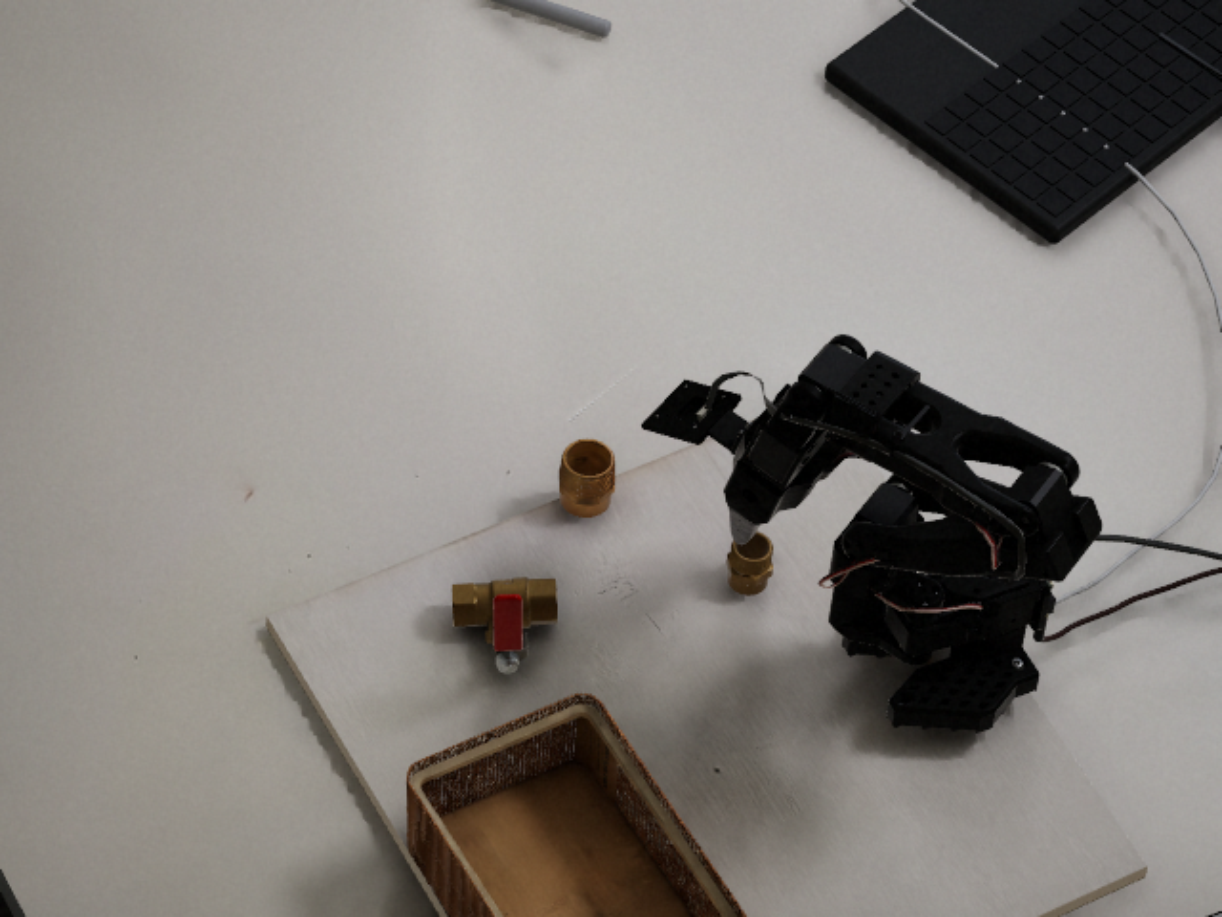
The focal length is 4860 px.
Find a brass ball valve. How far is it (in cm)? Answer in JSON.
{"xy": [472, 602], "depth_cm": 280.3}
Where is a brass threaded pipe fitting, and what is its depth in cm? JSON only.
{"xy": [592, 467], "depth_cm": 289.1}
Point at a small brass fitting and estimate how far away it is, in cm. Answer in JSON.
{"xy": [758, 564], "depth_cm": 283.1}
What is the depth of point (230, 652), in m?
2.816
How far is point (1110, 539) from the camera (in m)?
2.837
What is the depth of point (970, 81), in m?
3.128
